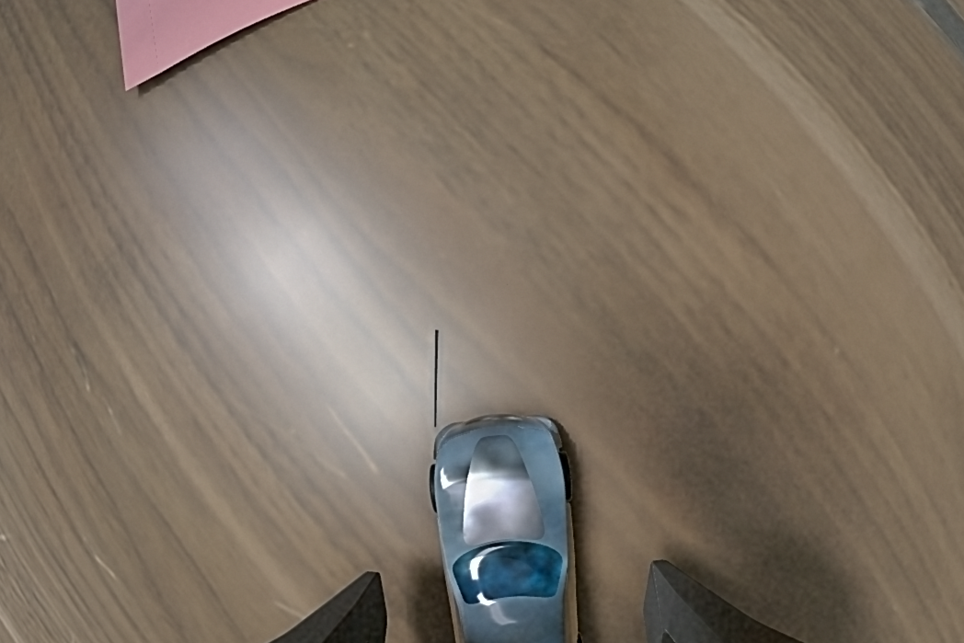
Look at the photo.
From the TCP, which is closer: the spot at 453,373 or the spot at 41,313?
The spot at 453,373 is the nearer one.
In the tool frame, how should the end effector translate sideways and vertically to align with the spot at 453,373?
It's 0.5 inches to the left and 1.4 inches up in the gripper's frame.
